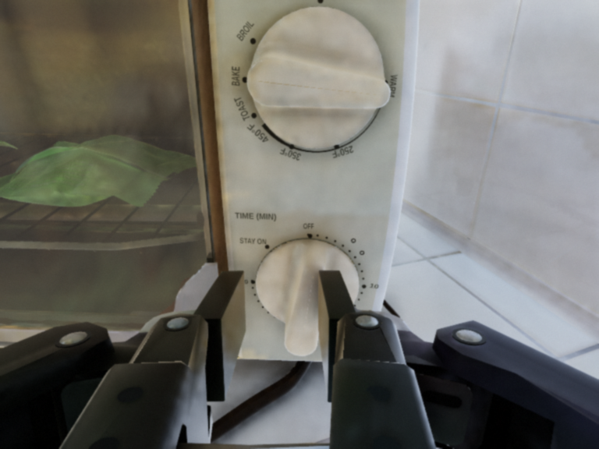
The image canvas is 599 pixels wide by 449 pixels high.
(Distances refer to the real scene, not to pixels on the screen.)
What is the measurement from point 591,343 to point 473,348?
0.653 feet

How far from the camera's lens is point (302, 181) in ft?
0.430

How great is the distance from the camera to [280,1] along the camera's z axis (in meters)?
0.111

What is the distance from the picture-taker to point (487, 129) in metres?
0.276

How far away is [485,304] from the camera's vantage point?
24.5 centimetres

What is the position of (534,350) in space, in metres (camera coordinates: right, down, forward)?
(0.042, 0.022, 0.068)

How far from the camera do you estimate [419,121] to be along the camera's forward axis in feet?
1.132

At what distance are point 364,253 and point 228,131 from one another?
0.213ft

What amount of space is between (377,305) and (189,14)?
0.120 metres

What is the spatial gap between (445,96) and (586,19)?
0.366 feet

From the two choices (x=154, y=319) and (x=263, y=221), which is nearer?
(x=154, y=319)

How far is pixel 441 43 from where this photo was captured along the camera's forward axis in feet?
1.004

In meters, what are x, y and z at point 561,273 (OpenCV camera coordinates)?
(0.163, 0.031, 0.238)

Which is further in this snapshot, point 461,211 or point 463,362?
point 461,211

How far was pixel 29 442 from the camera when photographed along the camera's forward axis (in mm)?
72

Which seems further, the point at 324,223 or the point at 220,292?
the point at 324,223

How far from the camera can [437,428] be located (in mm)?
72
